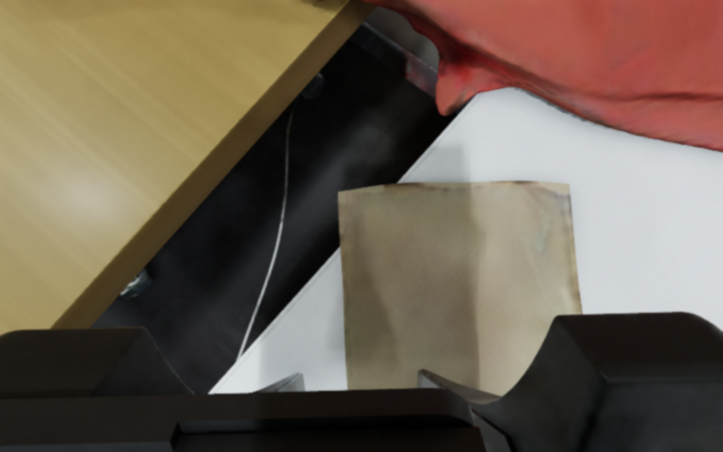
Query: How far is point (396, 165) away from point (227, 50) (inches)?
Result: 30.0 inches
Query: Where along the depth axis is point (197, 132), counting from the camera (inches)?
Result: 8.1 inches
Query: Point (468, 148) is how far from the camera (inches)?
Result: 7.9 inches
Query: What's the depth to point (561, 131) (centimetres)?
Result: 20.3 centimetres
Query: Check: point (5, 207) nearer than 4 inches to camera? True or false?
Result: False
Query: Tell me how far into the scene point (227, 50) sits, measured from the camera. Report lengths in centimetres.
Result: 21.4 centimetres
